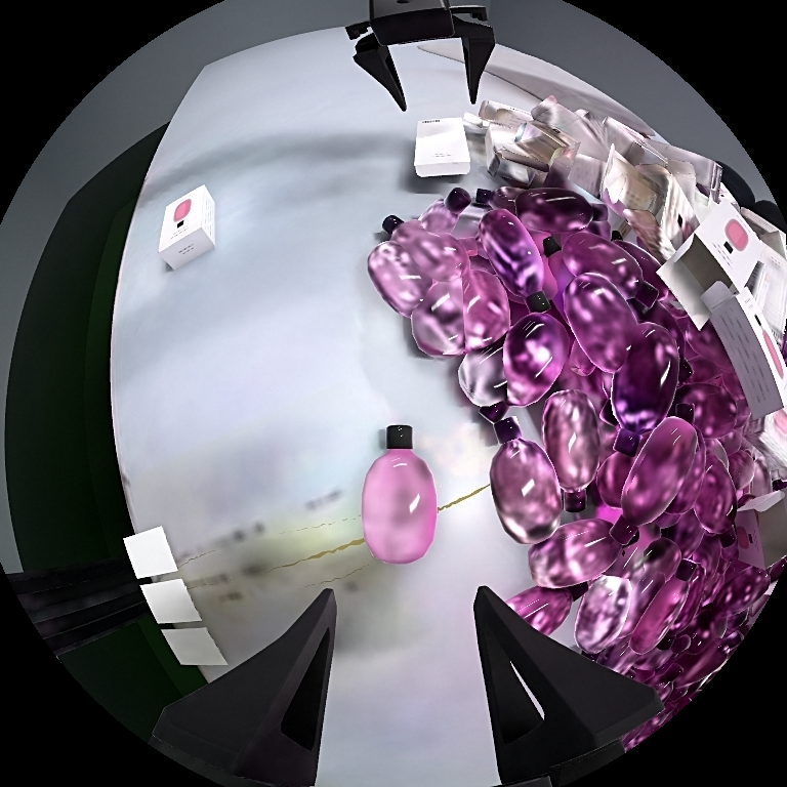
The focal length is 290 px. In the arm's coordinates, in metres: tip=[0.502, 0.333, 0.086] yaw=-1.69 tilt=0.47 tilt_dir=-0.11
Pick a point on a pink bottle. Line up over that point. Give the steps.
Pink bottle: at (395, 515)
Spot straight below the gripper: (402, 555)
Error right in the picture ≈ -0.004 m
Error up in the picture ≈ 0.027 m
Picture right, in the arm's axes = (cos(yaw), sin(yaw)) = (cos(-1.69), sin(-1.69)) = (-0.119, -0.993)
Picture up, in the arm's axes = (-sin(yaw), cos(yaw)) = (0.993, -0.119)
Move = error right × picture right + error up × picture up = -0.004 × (-0.119, -0.993) + 0.027 × (0.993, -0.119) = (0.027, 0.001) m
Target = tip + move = (0.502, 0.333) + (0.027, 0.001) = (0.529, 0.334) m
Length of the move = √(0.027² + 0.001²) = 0.027 m
Lined up before moving (within 0.02 m)? 0.027 ≥ 0.02, so no
